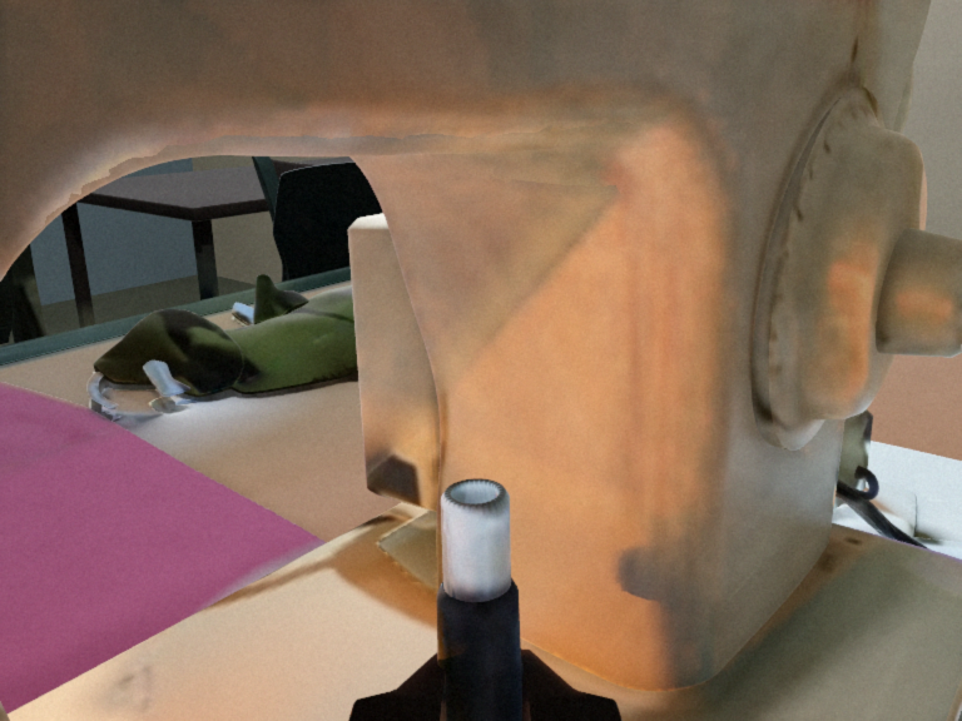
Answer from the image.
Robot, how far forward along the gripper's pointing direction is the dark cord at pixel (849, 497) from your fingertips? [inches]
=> 4.6
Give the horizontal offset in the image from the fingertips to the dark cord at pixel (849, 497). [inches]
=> 4.7 right
